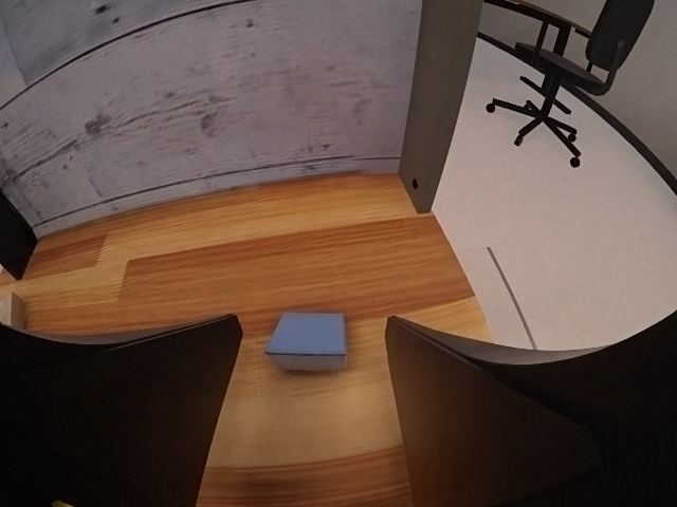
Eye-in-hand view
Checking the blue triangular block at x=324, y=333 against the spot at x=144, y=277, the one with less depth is the blue triangular block at x=324, y=333.
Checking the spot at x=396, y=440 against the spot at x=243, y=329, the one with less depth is the spot at x=396, y=440.
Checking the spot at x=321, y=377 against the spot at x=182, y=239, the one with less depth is the spot at x=321, y=377.
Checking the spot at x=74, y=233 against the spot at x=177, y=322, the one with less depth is the spot at x=177, y=322.
